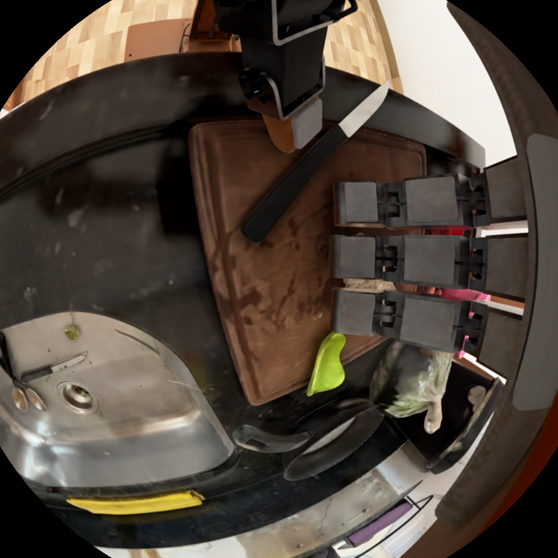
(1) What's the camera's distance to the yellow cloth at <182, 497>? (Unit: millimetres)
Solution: ~232 millimetres
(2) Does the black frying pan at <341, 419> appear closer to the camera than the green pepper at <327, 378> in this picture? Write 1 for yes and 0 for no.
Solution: 0
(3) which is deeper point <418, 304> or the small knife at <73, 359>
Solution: the small knife at <73, 359>
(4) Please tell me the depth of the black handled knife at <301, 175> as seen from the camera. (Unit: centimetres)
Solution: ~13.0 centimetres
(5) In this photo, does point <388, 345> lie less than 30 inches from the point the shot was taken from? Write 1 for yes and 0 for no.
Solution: 1
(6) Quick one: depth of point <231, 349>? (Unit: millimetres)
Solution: ~163 millimetres
